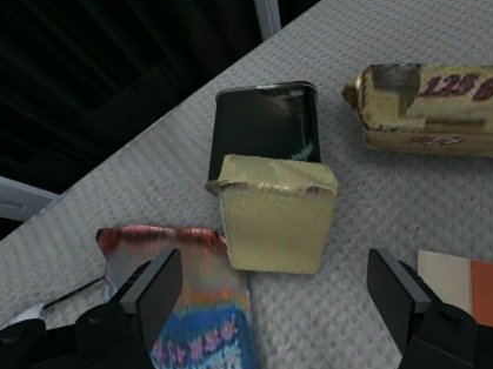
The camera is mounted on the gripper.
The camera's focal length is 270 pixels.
### How much should the claw move across and up or down to aim at the gold snack package at pixel (392, 105) in millimeters?
92 millimeters right and 76 millimeters up, then it's aligned.

### If the jaws kept going straight ahead, would they pass within 50 millimeters of pixel (191, 259)?
No

### From the tips of the fingers, how far is it to pixel (366, 81) in millimeters?
Pixel (366, 81) is 165 millimeters away.

### Give the sideways, vertical and forward/back distances from the fingertips to pixel (273, 167). Give it in millimeters.
Should be 0 millimeters left, 36 millimeters up and 45 millimeters forward.

### Give me the range from the camera to pixel (191, 259). Give it in millimeters.
Estimated at 217 millimeters.

